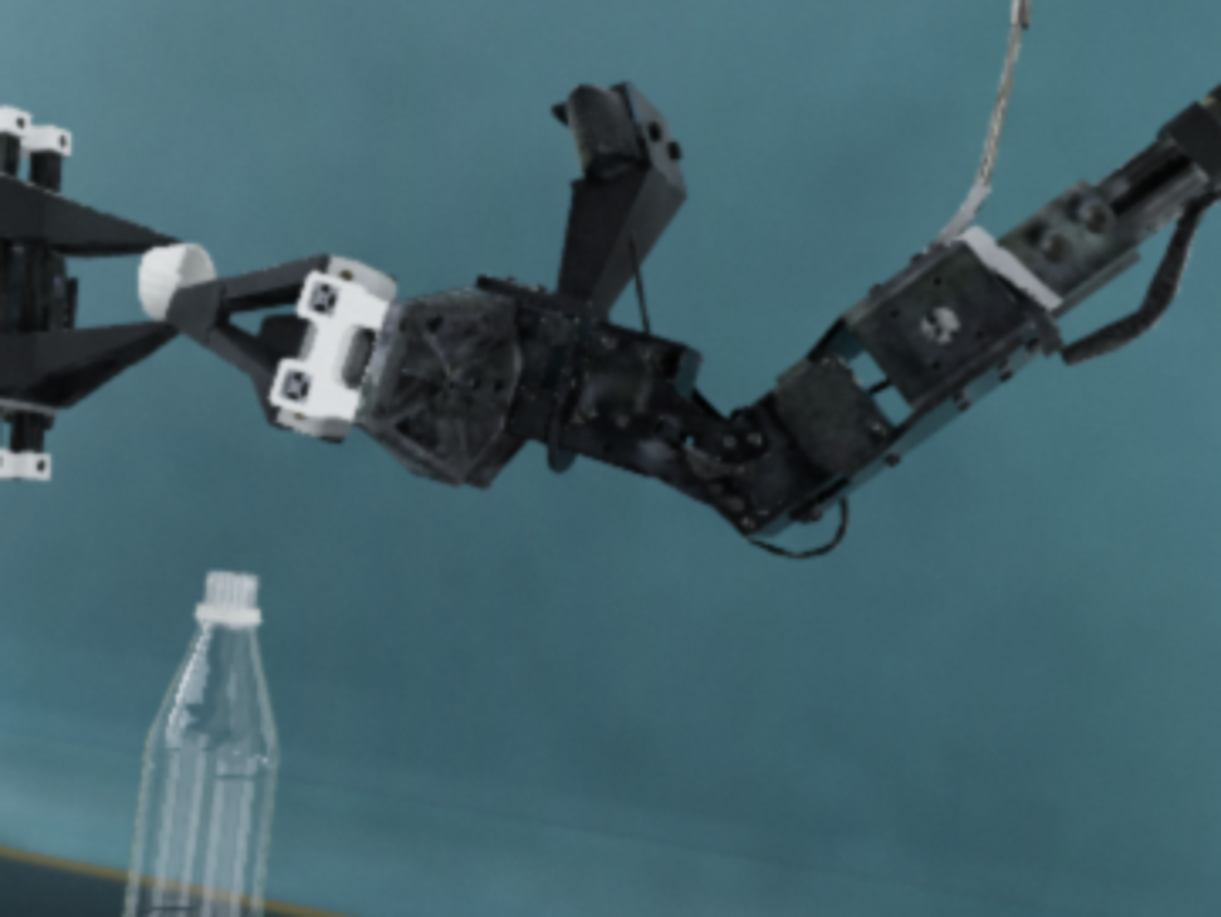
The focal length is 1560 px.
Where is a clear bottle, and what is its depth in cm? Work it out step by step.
Location: (218, 867)
Edges: (139, 793), (273, 811)
Span in pixels = √((273 − 139)² + (811 − 793)²) = 135 px
Physical span ≈ 6.3 cm
Depth = focal length × physical span / span in pixels = 1560 × 6.3 / 135 = 72.8 cm
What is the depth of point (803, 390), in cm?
50.6
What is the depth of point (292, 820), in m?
0.973
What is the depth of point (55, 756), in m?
1.041
